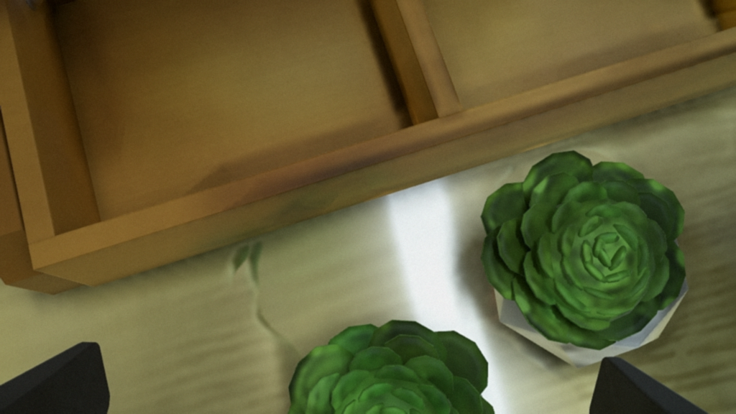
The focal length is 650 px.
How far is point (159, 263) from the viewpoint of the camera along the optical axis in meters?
0.236

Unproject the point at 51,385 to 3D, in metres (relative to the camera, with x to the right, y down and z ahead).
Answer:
(-0.046, 0.026, 0.095)

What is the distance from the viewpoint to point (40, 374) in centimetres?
9.6

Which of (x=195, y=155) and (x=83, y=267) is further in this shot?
(x=195, y=155)

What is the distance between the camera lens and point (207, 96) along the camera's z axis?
255mm

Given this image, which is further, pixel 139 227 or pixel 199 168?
pixel 199 168

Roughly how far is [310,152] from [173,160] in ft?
0.173

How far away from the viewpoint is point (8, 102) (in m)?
0.207

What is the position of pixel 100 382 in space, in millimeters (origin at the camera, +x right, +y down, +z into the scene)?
(-47, 31, 113)

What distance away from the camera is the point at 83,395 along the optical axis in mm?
106

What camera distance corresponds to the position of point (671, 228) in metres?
0.202

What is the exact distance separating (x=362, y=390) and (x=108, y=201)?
0.415 ft

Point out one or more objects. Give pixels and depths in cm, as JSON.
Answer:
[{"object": "green succulent", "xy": [577, 289], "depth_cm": 19.2}]

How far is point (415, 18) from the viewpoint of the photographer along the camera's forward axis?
0.215 metres

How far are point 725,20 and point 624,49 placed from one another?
4.2 cm

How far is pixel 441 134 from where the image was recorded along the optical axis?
20.6cm

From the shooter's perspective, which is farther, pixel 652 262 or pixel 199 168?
pixel 199 168

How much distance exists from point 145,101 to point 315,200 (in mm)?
86
